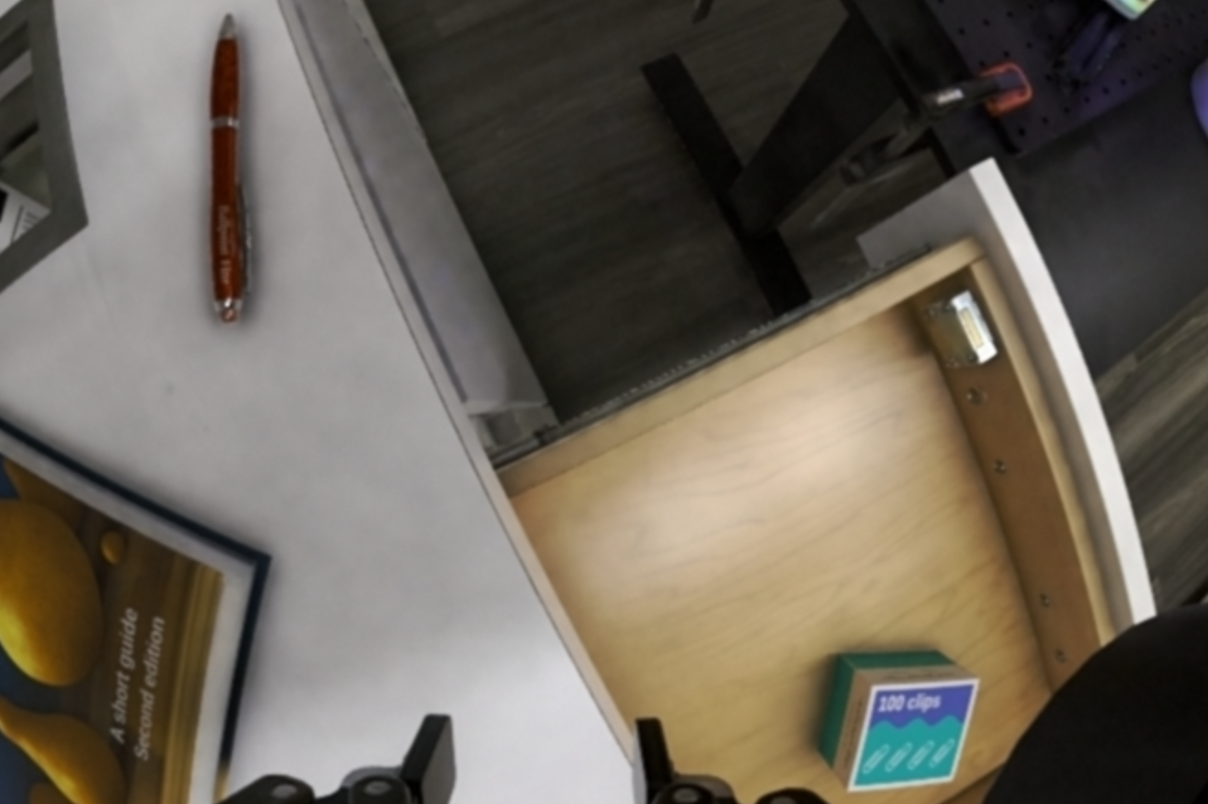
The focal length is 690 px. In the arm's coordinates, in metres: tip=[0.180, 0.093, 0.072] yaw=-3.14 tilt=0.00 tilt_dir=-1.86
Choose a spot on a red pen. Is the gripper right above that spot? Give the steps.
Red pen: pixel (223, 236)
Spot straight below the gripper: (553, 650)
Gap right in the picture ≈ -0.124 m
Gap up in the picture ≈ 0.150 m
Picture right, in the arm's axes = (cos(yaw), sin(yaw)) = (cos(-3.14), sin(-3.14)) = (-1.000, -0.002)
Picture up, in the arm's axes = (-sin(yaw), cos(yaw)) = (0.002, -1.000)
Move = gap right · picture right + gap up · picture up = -0.124 · (-1.000, -0.002) + 0.150 · (0.002, -1.000) = (0.124, -0.150) m
Target = tip + move = (0.180, 0.093) + (0.124, -0.150) = (0.304, -0.057) m
Distance to move = √(0.124² + (-0.150)²) = 0.195 m
Lined up (within 0.02 m)? 0.195 ≥ 0.02, so no
